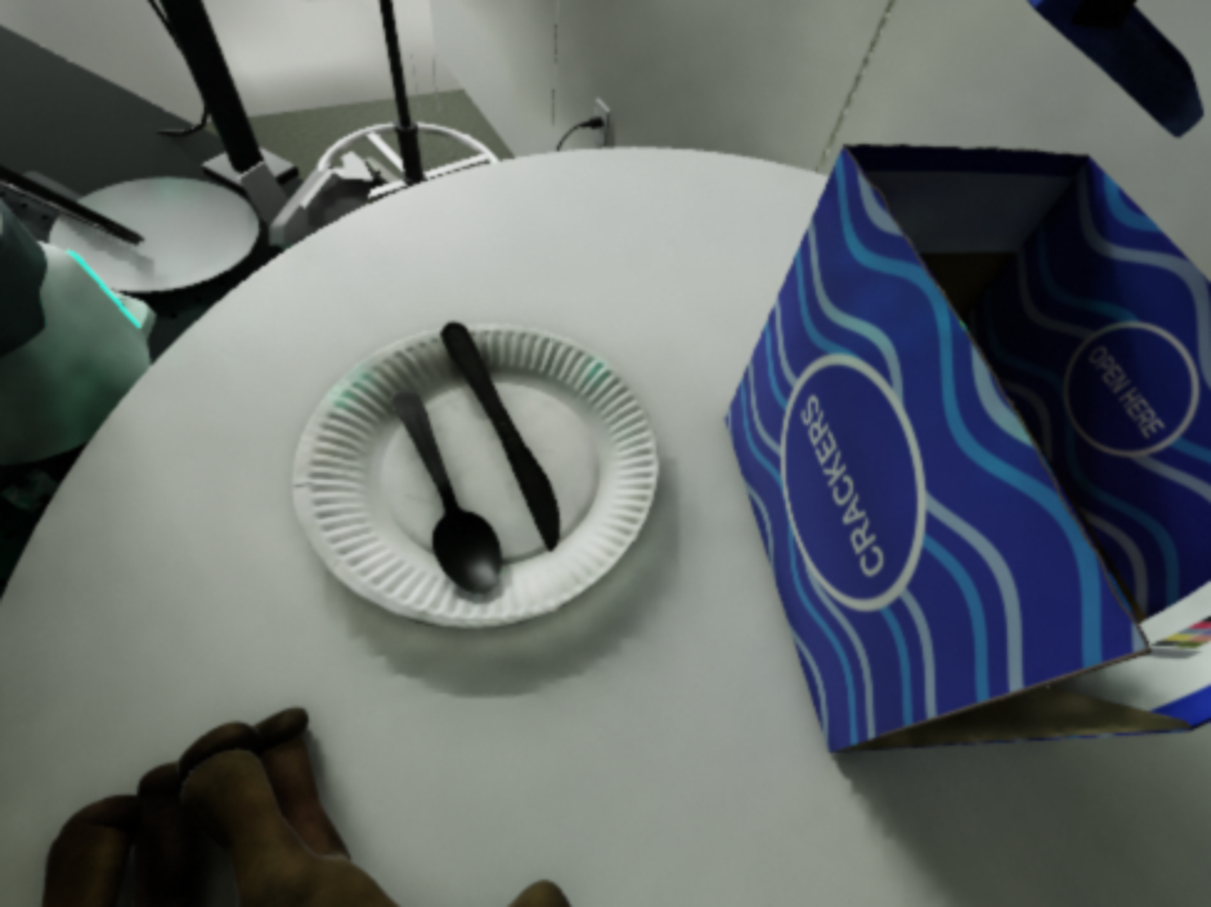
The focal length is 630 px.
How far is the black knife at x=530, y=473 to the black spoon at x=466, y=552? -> Approximately 6.6 cm
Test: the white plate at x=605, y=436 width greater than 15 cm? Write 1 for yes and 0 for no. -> 1
